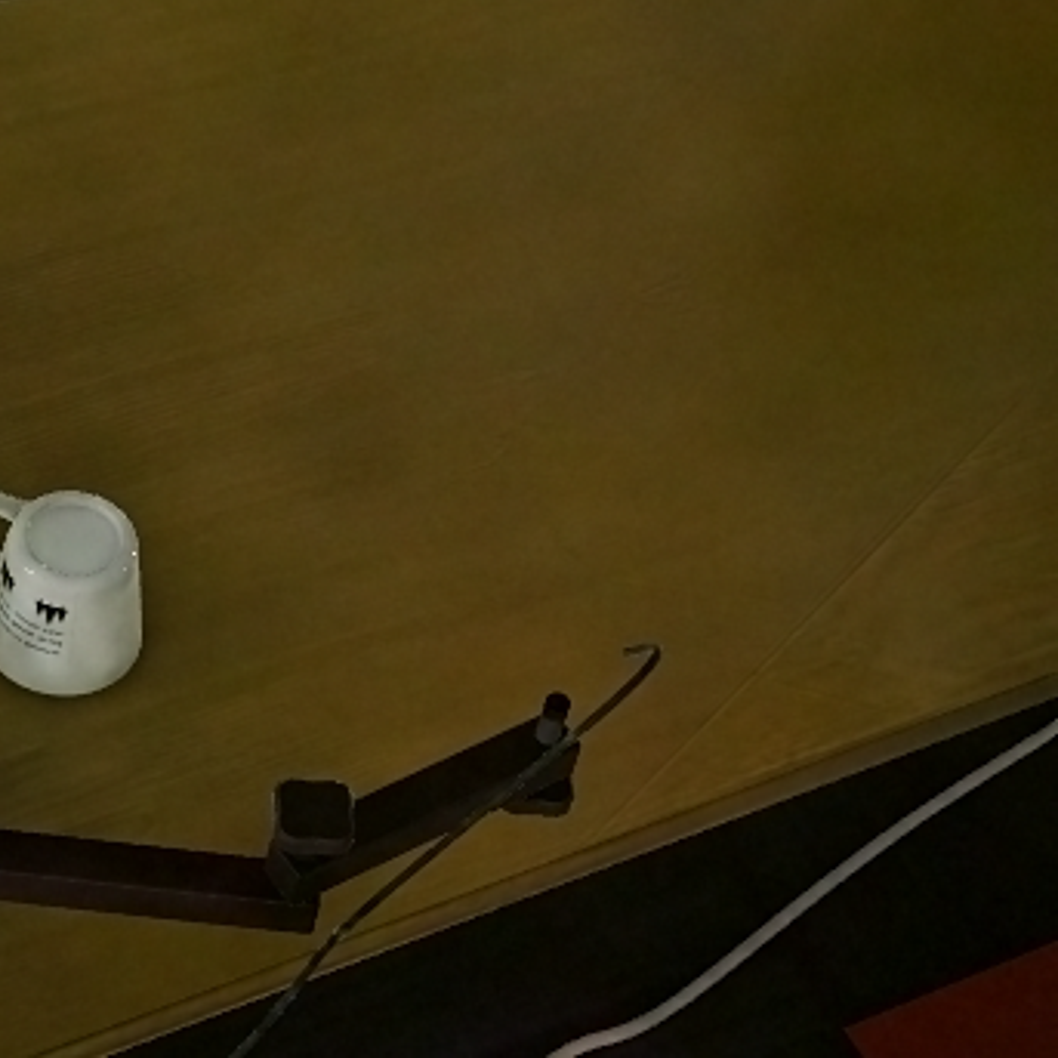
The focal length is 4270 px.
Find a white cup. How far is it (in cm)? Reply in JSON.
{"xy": [78, 559], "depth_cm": 244.2}
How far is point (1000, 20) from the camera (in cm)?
296.4
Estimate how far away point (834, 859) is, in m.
3.418
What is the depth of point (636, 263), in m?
2.770
